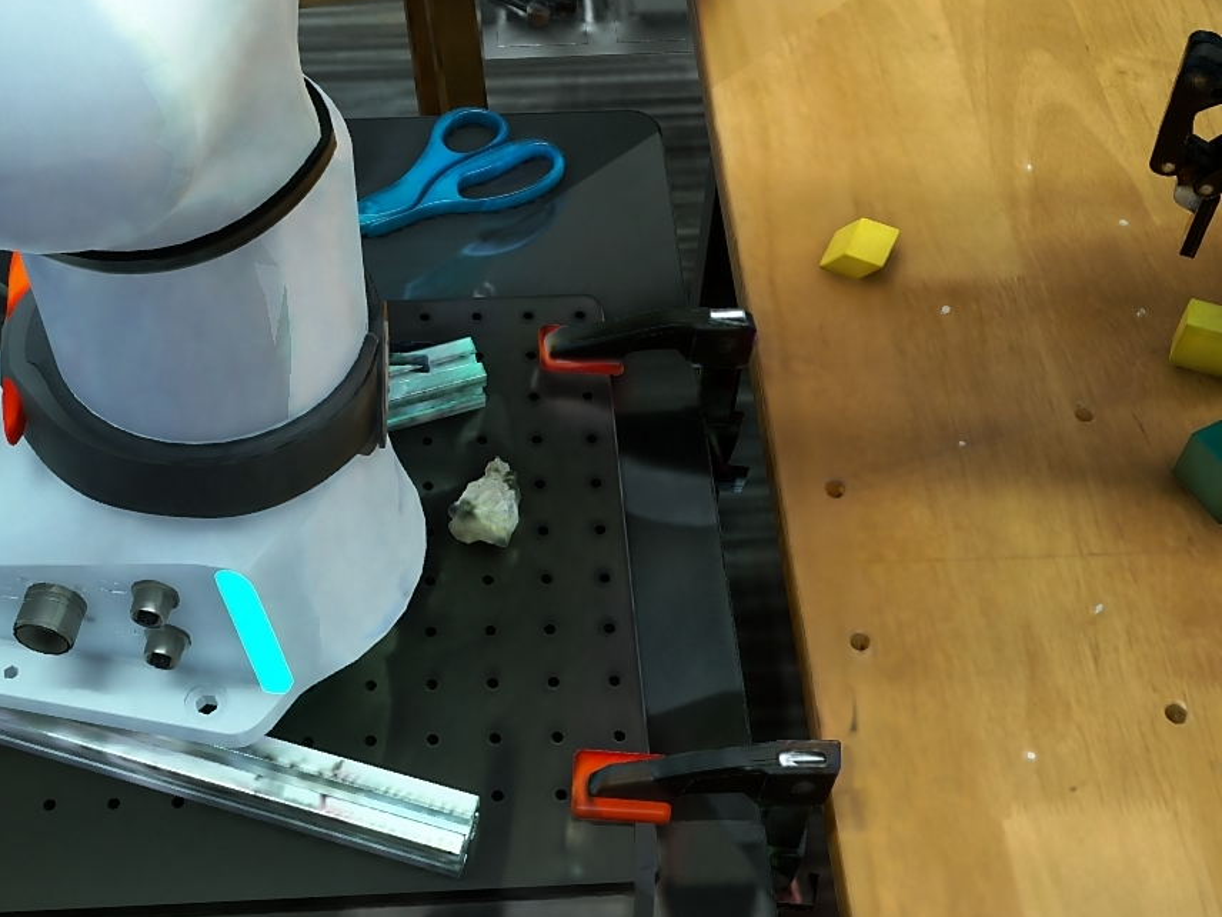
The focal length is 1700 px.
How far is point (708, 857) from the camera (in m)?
0.679
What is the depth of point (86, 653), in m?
0.661
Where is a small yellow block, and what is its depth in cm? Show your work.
Location: (871, 250)
Edges: (845, 276), (873, 221)
Span in pixels = sqrt((873 - 845)^2 + (276 - 221)^2) = 62 px
Actual span: about 3.2 cm
Depth = focal length * actual span / span in pixels = 1700 * 3.2 / 62 = 87.7 cm
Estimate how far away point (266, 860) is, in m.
0.664
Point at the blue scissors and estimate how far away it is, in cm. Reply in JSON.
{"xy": [446, 167], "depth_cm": 91.0}
